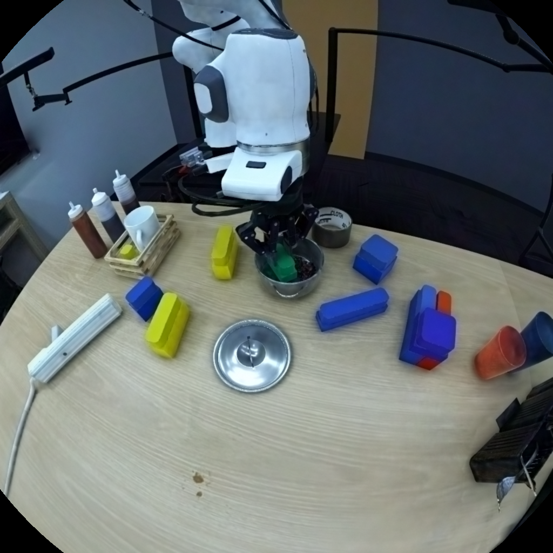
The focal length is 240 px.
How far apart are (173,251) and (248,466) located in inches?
18.14

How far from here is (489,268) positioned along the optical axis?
1.479ft

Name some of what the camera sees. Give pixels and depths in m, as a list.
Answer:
- yellow toy block (175, 311): 0.366 m
- pot lid (240, 356): 0.353 m
- orange cup (498, 358): 0.244 m
- square blue block (381, 254): 0.409 m
- purple toy block (430, 323): 0.294 m

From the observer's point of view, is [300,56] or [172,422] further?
[172,422]

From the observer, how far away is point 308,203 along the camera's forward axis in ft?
1.222

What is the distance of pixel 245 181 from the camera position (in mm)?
225

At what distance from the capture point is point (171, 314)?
0.353 meters

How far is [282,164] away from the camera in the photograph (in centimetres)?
22.8

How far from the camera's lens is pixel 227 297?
43.4cm

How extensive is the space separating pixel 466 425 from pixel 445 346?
161mm

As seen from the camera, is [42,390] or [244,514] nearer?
[244,514]

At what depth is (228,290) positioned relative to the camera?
1.461ft

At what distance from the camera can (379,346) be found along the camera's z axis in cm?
35.9

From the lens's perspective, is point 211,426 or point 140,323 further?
point 140,323

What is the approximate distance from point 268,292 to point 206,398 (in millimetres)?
213

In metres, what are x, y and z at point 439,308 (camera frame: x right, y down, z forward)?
(0.267, 0.052, 0.330)

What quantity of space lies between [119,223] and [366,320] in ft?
1.974

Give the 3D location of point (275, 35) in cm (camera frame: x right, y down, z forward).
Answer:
(-0.1, -22.3, 14.2)
